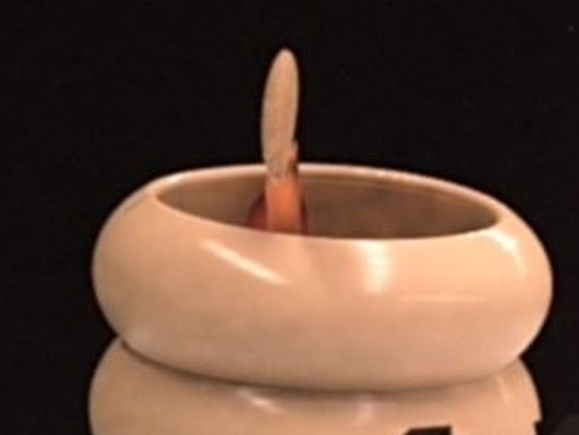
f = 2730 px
Query: The spot at pixel <508, 336> is how far from the camera? Give it in metres. Use a full sentence.
Result: In camera coordinates, the spot at pixel <508, 336> has a depth of 0.60m.
Query: Tell me the distance from the camera to the spot at pixel <554, 399>. Give it in metres. Use a full sentence.
Result: In this image, the depth of the spot at pixel <554, 399> is roughly 1.75m.
Query: Work out how far the spot at pixel <58, 340> is from the spot at pixel <253, 105>. Give it in metres. Use a full sentence.
Result: Measured in 3D, the distance from the spot at pixel <58, 340> to the spot at pixel <253, 105> is 0.21m.
Query: Need depth of the spot at pixel <58, 340> from the camera. Give it in metres. Use a full sentence.
Result: Relative to the camera, the spot at pixel <58, 340> sits at a depth of 1.77m.
Query: how much deeper in the frame is the spot at pixel <59, 2> than the spot at pixel <203, 347>
Give it in metres. Use a full sentence.
Result: Depth-wise, the spot at pixel <59, 2> exceeds the spot at pixel <203, 347> by 1.14m.
Query: What is the true 3D distance from the spot at pixel <559, 39> to the spot at pixel <203, 347>? Give it in metres. Use a full sentence.
Result: Measured point to point, the spot at pixel <559, 39> and the spot at pixel <203, 347> are 1.14m apart.
Query: From this vantage point, how far off is the spot at pixel <253, 105>? Give it in metres. Use a full sentence.
Result: From the viewpoint of this photo, the spot at pixel <253, 105> is 1.70m away.
